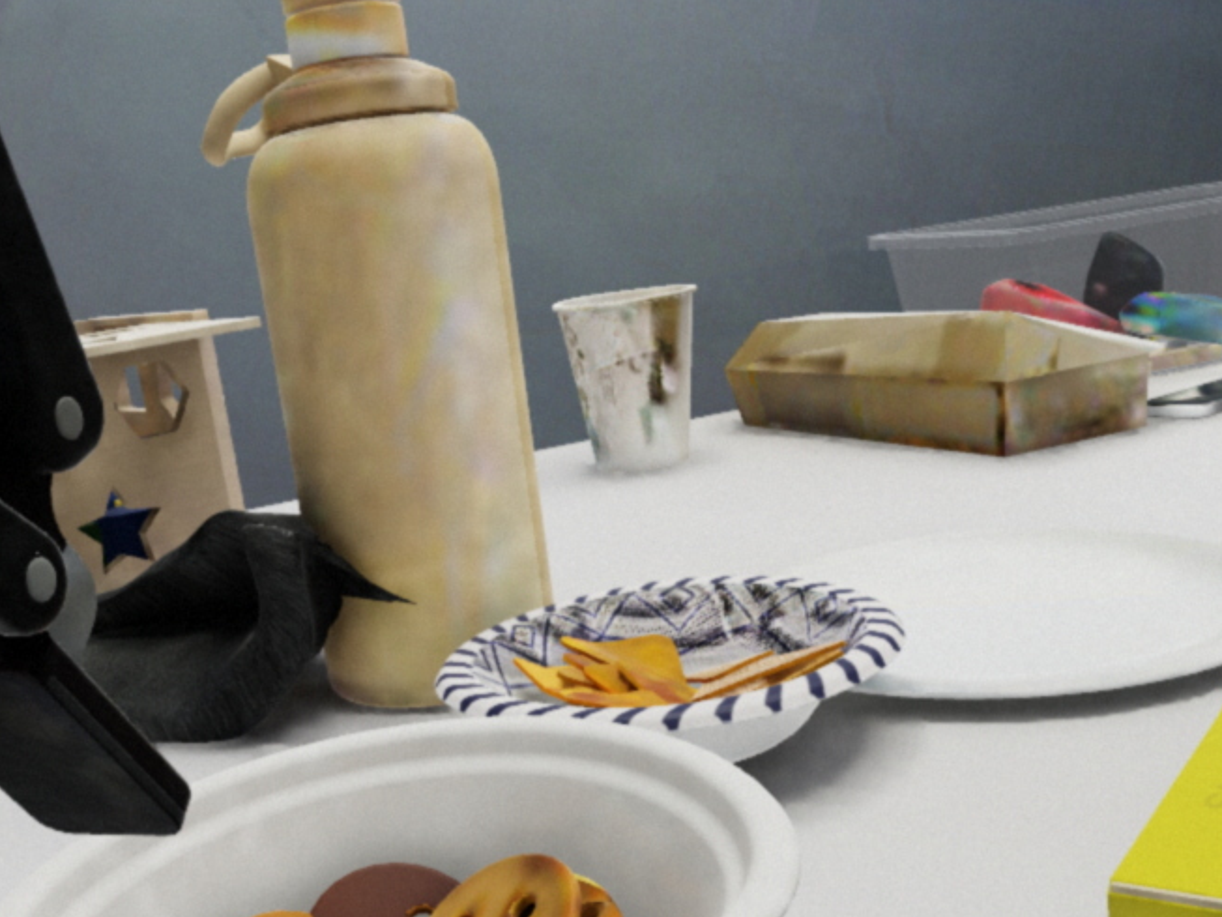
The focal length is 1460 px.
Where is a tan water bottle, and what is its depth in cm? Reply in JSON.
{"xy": [446, 377], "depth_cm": 49.9}
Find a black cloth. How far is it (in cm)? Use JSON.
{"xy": [274, 590], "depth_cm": 49.3}
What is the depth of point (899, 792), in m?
0.406
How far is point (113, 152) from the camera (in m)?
1.892
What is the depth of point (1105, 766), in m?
0.404
